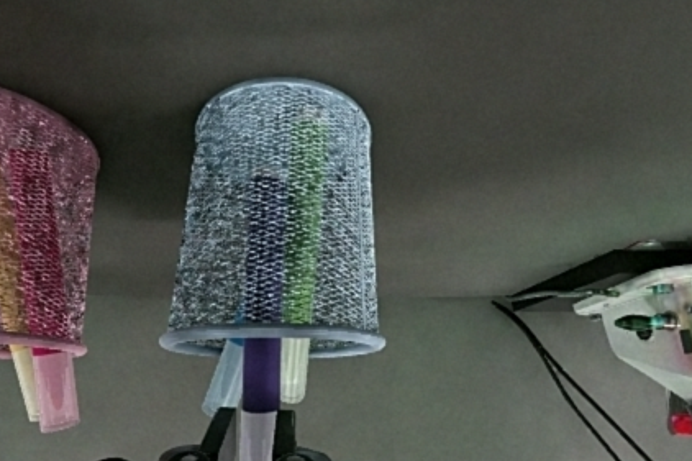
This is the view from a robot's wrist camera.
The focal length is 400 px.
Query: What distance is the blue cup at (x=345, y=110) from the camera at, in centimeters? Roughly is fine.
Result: about 17cm
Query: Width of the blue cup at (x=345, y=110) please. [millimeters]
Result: about 73mm
